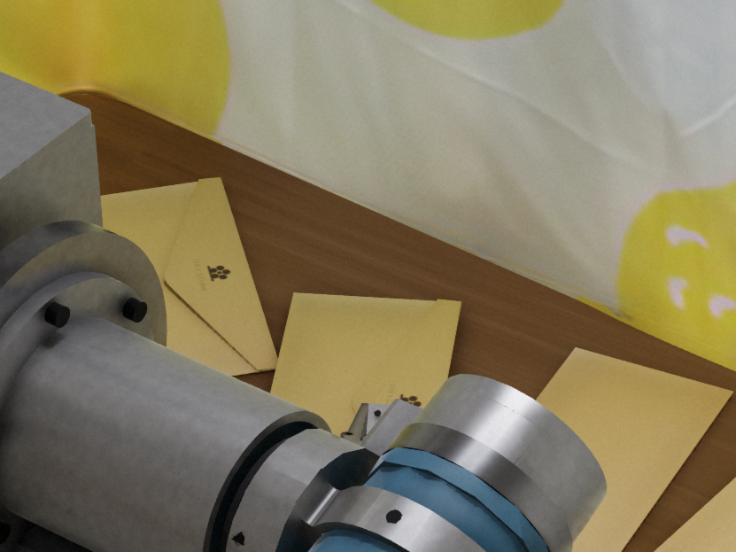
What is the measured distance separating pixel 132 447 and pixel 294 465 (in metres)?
0.07

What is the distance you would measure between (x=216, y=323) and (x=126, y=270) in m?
0.87

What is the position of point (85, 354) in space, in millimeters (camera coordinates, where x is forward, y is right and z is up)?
(1923, -121, -34)

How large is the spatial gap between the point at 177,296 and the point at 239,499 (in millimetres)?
1009

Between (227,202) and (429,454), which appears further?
(227,202)

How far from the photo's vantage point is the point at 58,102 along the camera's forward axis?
6.535 feet

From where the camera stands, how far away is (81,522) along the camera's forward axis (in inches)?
75.29

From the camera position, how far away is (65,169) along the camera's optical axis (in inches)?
78.12

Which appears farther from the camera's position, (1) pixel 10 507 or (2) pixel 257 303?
(2) pixel 257 303

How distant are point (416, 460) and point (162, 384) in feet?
0.40

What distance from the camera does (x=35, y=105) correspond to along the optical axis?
1990mm

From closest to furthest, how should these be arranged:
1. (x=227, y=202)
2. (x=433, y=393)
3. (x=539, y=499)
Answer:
(x=539, y=499) → (x=433, y=393) → (x=227, y=202)

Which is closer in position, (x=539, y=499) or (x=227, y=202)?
(x=539, y=499)

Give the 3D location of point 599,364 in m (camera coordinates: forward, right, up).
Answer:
(2.806, 0.144, -0.055)

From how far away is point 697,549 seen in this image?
266.0 centimetres

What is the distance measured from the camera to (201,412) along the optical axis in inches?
74.39

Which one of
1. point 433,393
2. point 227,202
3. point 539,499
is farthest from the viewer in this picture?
point 227,202

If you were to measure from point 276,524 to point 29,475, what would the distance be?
0.12 m

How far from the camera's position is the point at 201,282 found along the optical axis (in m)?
2.88

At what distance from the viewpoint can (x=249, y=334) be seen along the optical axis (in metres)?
2.84

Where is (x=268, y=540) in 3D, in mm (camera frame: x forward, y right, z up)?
(1857, -41, -109)

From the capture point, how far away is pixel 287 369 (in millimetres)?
2799

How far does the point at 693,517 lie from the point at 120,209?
48.5cm
